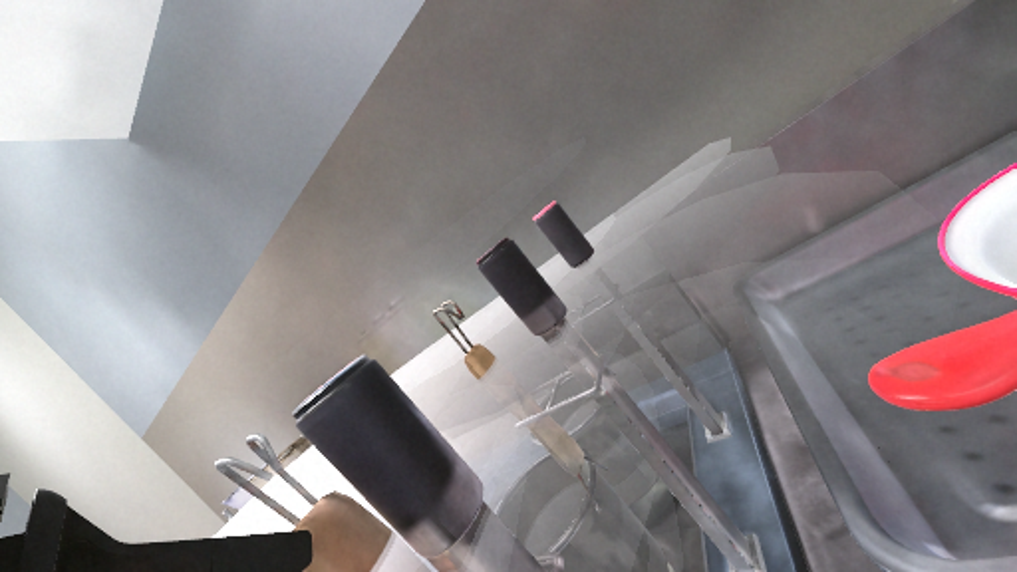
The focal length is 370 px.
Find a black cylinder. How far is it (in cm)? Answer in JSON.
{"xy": [529, 286], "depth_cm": 26.2}
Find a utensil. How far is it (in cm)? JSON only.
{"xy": [338, 539], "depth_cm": 17.0}
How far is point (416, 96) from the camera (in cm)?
62.6
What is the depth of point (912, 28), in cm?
40.7
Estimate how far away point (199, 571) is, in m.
0.106
